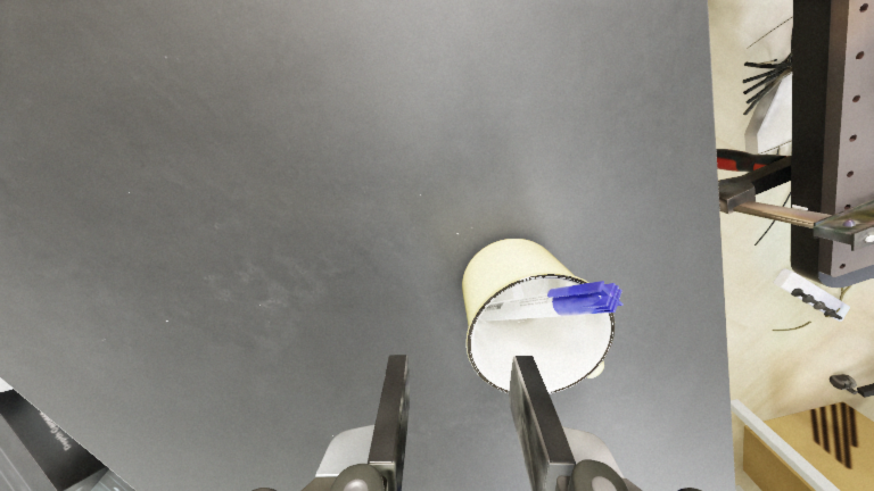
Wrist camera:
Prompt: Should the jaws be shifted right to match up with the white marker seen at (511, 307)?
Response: Yes

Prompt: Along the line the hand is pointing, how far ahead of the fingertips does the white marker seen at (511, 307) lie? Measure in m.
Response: 0.109 metres forward.

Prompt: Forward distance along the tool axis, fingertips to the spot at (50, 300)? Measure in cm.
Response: The spot at (50, 300): 15.5 centimetres.

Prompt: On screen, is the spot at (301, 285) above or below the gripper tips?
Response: The spot at (301, 285) appears above the gripper tips in the image.

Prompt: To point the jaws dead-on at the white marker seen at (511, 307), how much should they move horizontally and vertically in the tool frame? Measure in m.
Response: The gripper should go 0.047 metres right and 0.041 metres down.

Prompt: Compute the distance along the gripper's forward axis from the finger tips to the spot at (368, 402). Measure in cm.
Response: Approx. 16.1 centimetres.

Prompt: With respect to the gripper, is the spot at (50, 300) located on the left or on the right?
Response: Confirmed: left.

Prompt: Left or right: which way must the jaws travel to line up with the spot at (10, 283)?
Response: For the spot at (10, 283), it's left.

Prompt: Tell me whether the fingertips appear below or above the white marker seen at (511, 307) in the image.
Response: In the image, the fingertips are below the white marker seen at (511, 307).

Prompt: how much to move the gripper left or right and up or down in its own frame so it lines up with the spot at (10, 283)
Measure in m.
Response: The in-plane displacement from the gripper axis to the spot at (10, 283) amounts to 0.384 metres left and 0.046 metres down.

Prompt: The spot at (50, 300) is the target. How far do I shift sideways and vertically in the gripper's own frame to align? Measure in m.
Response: Aligning the claw with the spot at (50, 300) in the gripper frame takes 0.358 metres left and 0.063 metres down.

